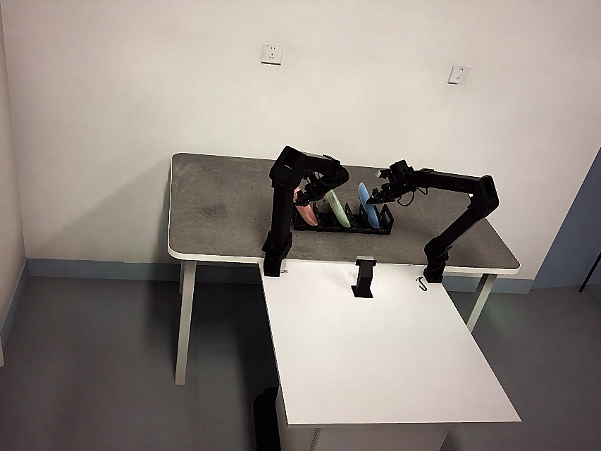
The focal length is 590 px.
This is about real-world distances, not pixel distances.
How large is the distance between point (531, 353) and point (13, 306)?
256.6 cm

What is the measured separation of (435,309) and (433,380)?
347 millimetres

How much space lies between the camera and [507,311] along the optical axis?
3.38m

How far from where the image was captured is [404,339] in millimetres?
1872

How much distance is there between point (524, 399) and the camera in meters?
2.82

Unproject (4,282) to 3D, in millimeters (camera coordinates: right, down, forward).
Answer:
(-1271, 243, 2499)

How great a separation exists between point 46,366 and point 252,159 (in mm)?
1273

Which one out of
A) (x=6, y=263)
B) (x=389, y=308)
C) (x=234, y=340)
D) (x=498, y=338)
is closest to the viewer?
(x=389, y=308)

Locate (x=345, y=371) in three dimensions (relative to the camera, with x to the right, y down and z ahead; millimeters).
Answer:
(130, 420, 1707)

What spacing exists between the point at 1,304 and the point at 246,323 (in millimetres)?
1108

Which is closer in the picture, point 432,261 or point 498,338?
point 432,261

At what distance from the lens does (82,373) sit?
2479mm

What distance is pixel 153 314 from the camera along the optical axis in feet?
9.35

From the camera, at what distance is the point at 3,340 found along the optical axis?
2.50m

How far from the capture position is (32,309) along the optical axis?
8.965ft

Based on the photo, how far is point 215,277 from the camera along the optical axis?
122.51 inches

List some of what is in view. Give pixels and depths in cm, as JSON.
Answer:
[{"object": "green plate", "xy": [335, 206], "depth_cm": 224.9}, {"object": "blue plate", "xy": [361, 191], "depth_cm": 230.8}]

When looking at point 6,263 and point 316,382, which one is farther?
point 6,263
